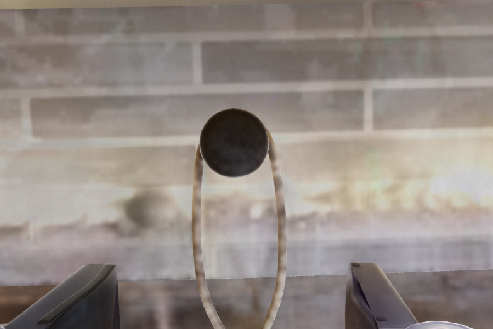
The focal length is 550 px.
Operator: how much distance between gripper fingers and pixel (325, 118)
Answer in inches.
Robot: Approximately 3.2 in.
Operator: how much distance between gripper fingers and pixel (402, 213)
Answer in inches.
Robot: Approximately 3.3 in.
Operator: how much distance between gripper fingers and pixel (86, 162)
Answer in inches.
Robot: Approximately 3.4 in.
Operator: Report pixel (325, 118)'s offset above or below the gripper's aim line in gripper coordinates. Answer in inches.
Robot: 1.5 in up.
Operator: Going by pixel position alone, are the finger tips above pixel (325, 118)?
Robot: No.
